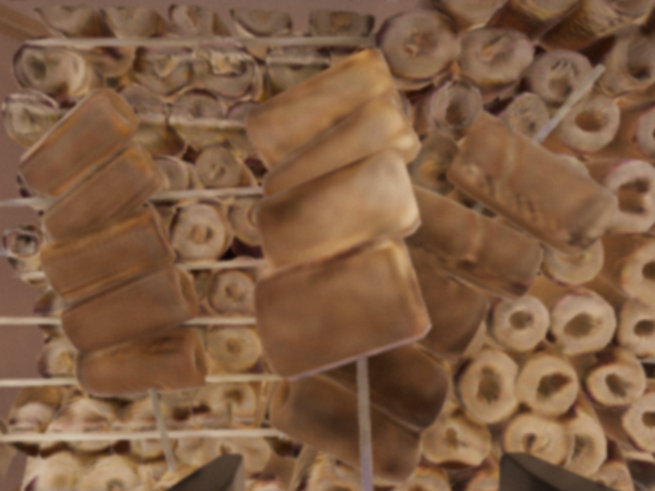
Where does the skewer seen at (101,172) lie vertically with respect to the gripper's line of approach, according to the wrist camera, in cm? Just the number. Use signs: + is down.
-5.8

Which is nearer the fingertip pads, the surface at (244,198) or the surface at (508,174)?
surface at (508,174)

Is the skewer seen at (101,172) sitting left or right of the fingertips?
left

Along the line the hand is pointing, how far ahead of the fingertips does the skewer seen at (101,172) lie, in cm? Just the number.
7.9

